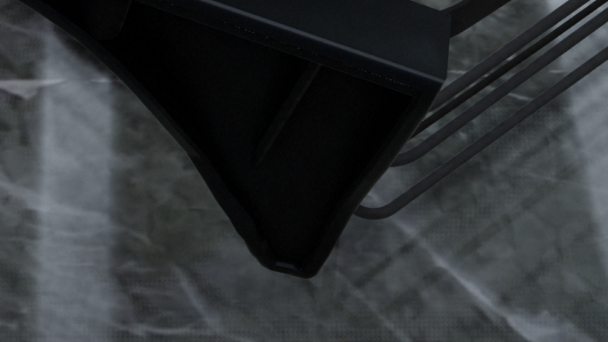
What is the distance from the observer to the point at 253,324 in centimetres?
63.1

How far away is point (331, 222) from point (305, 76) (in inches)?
2.00

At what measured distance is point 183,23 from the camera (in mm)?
408

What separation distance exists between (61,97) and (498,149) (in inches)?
5.61

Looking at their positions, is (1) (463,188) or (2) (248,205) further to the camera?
(1) (463,188)

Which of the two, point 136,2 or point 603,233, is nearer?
point 136,2

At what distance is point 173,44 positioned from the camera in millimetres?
412

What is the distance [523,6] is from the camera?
740mm

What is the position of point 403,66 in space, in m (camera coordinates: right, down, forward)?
(0.018, -0.019, 0.386)

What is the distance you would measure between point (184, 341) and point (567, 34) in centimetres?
18.9

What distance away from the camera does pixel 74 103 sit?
0.697 metres

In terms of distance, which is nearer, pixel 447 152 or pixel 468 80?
pixel 468 80

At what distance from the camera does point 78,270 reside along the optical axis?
644mm

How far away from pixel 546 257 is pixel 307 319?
7.8 centimetres

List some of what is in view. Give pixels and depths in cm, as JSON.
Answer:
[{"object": "black wire dish rack", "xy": [466, 155], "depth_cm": 65.0}]

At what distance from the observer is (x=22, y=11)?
0.729 metres

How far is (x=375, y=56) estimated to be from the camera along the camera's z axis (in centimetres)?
38.6

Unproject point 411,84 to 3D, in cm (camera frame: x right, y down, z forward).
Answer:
(1.9, -1.6, 38.8)
